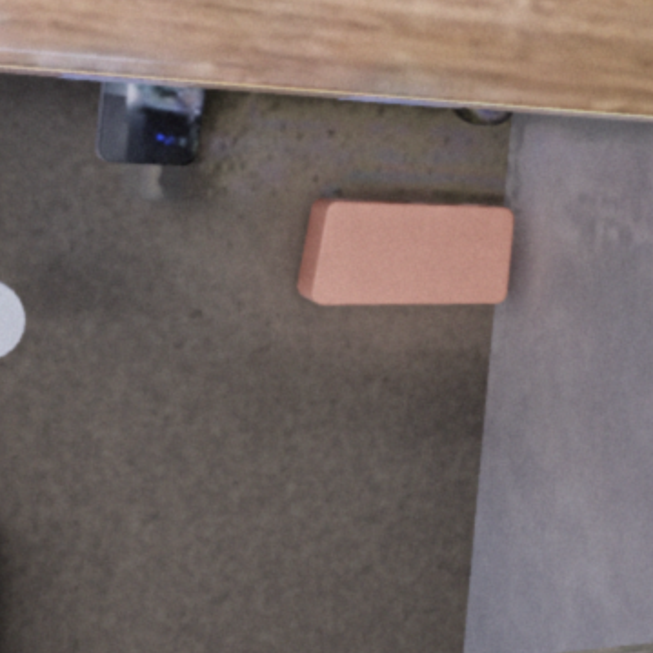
Which is at less depth: the surface at <133, 66> or the salmon-pink rectangular block located at <435, 255>?
[A] the salmon-pink rectangular block located at <435, 255>
[B] the surface at <133, 66>
[B] the surface at <133, 66>
Could you estimate how far the surface at <592, 191> is from the camera?
[A] 172.9 centimetres
[B] 104.6 centimetres
[C] 285.8 centimetres
[B] 104.6 centimetres
Depth estimate for the surface at <13, 153>, please.
[A] 107.1 centimetres
[B] 195.4 centimetres
[A] 107.1 centimetres
Can you tell how far the surface at <62, 615> is from the camera?
[A] 44.4 centimetres
[B] 186.4 centimetres
[C] 71.7 centimetres
[D] 115.6 centimetres
[D] 115.6 centimetres
Estimate depth: the surface at <202, 477>.
[A] 56.5 centimetres
[B] 81.4 centimetres
[C] 39.2 centimetres
[D] 117.3 centimetres
[D] 117.3 centimetres
Work out how far the surface at <284, 200> is from the camera's viewpoint.
[A] 115.0 centimetres
[B] 77.1 centimetres
[A] 115.0 centimetres
